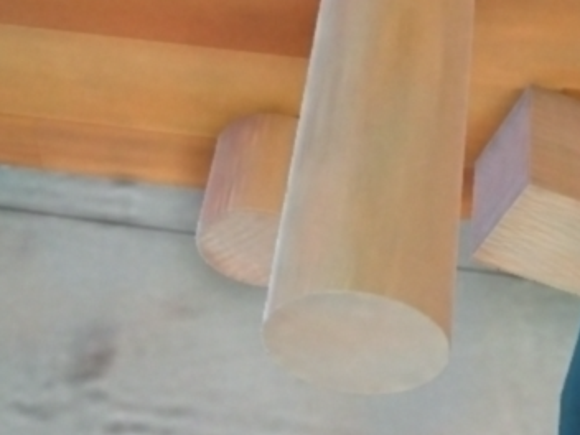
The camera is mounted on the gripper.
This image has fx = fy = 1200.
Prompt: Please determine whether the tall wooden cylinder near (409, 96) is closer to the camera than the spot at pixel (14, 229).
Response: yes

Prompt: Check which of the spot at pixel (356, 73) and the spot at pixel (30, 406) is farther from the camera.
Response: the spot at pixel (30, 406)

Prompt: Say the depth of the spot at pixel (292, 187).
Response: 0.191 m

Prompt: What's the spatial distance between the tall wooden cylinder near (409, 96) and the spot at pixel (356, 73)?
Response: 0.010 m

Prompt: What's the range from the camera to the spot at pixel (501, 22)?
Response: 0.245 m

